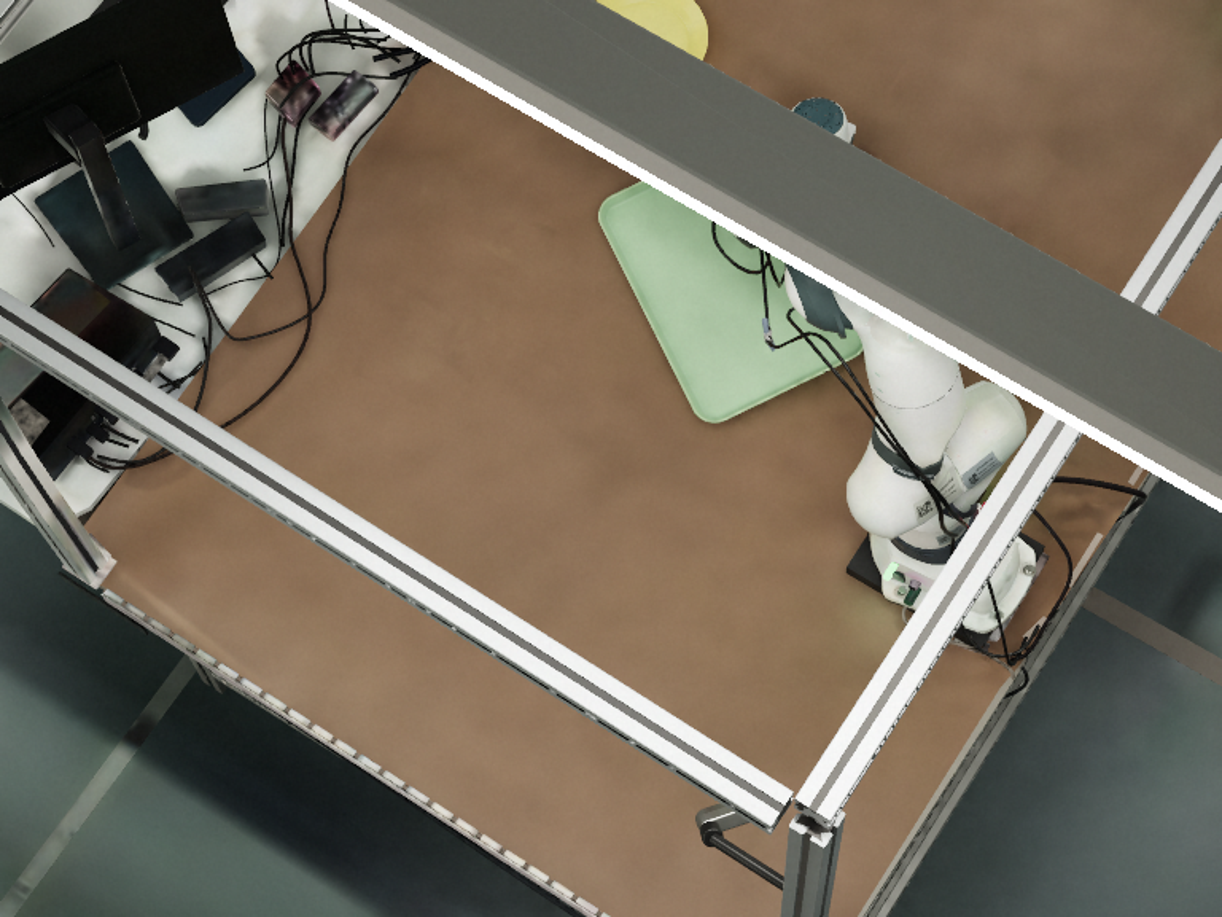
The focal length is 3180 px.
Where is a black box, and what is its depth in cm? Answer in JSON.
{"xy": [241, 241], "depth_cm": 454.1}
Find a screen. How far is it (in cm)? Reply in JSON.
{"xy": [46, 128], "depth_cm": 431.6}
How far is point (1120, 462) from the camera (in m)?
4.401
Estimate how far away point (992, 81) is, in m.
4.603
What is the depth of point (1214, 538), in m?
5.111
